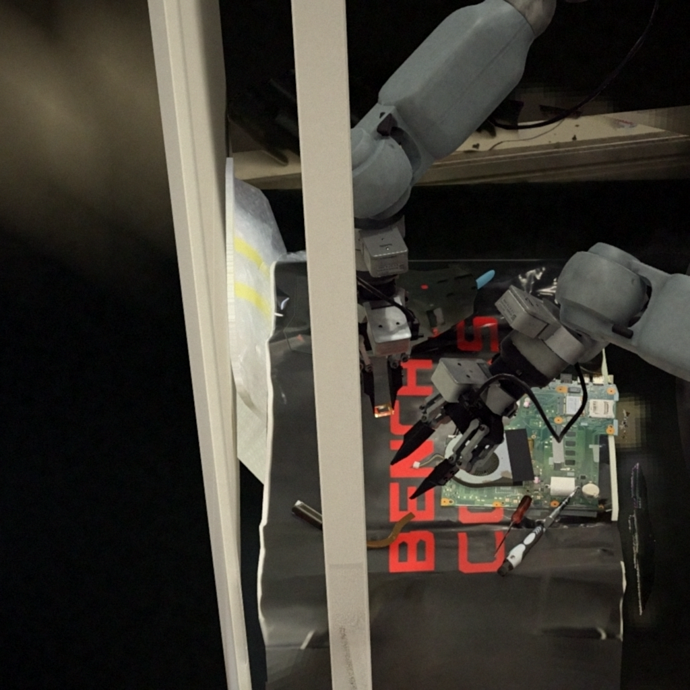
In camera coordinates, the point at (567, 300) has a depth of 2.38 m.
In camera coordinates, the point at (588, 412) has a depth of 2.66 m.
In camera coordinates, the point at (239, 381) has a depth of 2.70 m.
